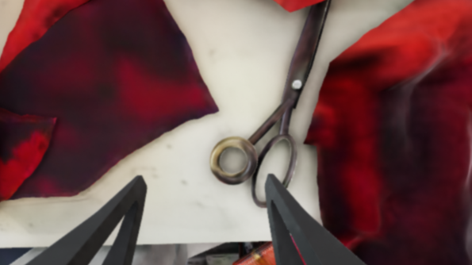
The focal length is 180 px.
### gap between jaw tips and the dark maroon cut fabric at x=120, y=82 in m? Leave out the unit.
0.153

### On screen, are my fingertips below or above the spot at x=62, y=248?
above

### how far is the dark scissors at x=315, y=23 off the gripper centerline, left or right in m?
right by 0.097

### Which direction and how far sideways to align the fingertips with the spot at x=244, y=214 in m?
right by 0.041

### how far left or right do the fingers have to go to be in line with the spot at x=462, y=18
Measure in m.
right by 0.166

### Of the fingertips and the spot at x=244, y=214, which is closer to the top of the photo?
the fingertips

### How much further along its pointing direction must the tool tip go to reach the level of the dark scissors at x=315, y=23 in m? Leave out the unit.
0.125

